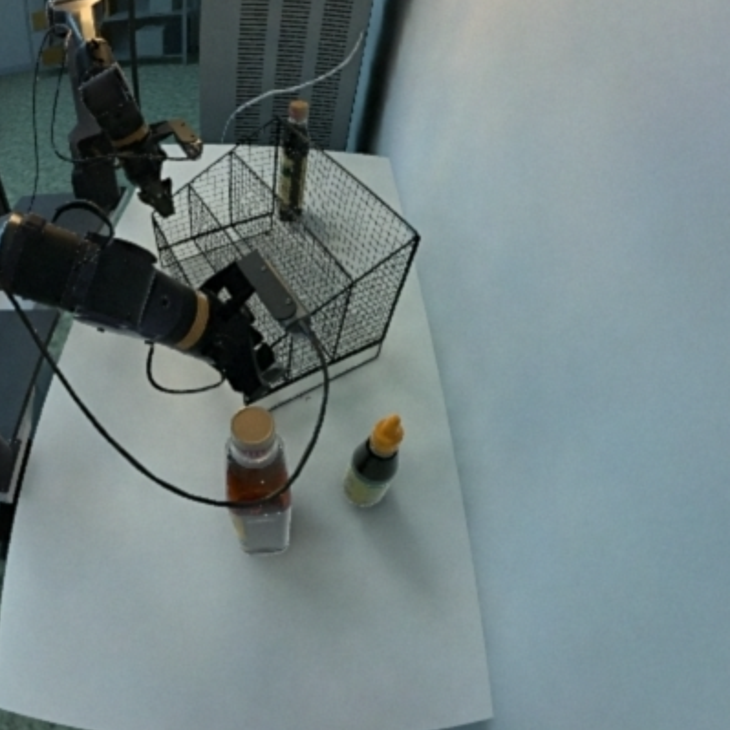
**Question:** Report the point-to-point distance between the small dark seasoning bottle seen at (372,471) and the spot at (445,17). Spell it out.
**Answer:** eighty-one centimetres

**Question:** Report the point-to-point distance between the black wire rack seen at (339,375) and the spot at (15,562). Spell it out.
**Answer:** fifty-two centimetres

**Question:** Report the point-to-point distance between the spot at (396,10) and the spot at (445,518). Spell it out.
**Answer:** one hundred thirty-six centimetres

